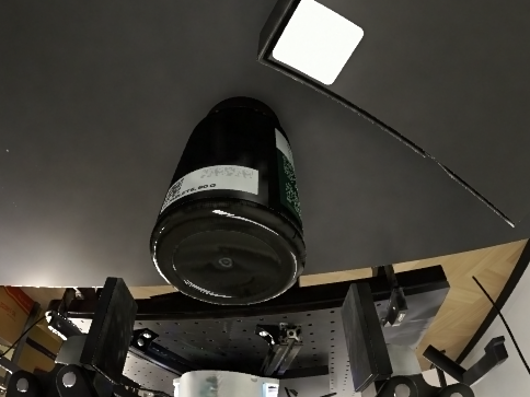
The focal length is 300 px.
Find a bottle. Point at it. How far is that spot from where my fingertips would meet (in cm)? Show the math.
Where the fingertips would meet: at (238, 271), depth ≈ 12.2 cm
Bottle: at (210, 255), depth ≈ 11.6 cm
Forward = object depth − fingertip depth = 11.6 − 12.2 = -0.6 cm
Right of the fingertips ≈ -1.0 cm
Down from the fingertips ≈ -0.7 cm
Straight-line distance = √(forward² + right² + down²) = √((-0.6)² + (-1.0)² + (-0.7)²) = 1.4 cm
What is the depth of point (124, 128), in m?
0.198
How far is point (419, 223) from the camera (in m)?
0.263
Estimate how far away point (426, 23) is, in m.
0.084
